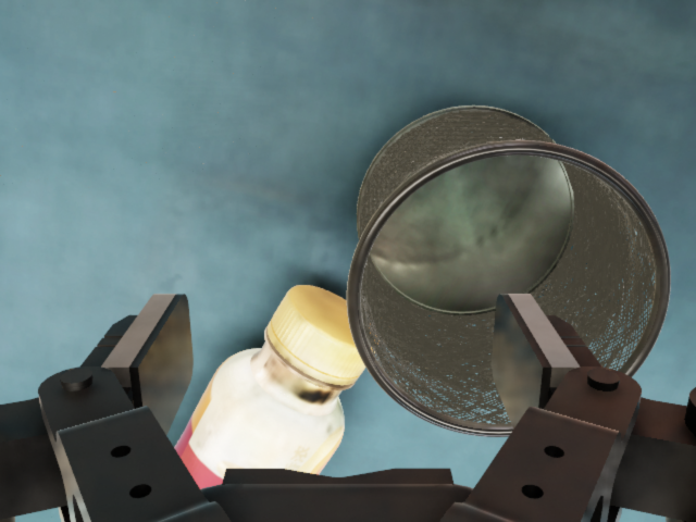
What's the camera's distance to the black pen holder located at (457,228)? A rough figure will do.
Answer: About 11 inches
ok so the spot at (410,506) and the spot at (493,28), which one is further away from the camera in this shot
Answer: The spot at (493,28)
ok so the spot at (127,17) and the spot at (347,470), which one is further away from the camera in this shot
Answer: The spot at (347,470)
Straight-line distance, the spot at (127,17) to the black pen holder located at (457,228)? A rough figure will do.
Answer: About 6 inches
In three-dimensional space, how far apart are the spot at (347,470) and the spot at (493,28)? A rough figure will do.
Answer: About 8 inches
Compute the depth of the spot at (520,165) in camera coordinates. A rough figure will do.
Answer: About 10 inches
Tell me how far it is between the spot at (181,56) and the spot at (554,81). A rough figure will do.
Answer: About 5 inches
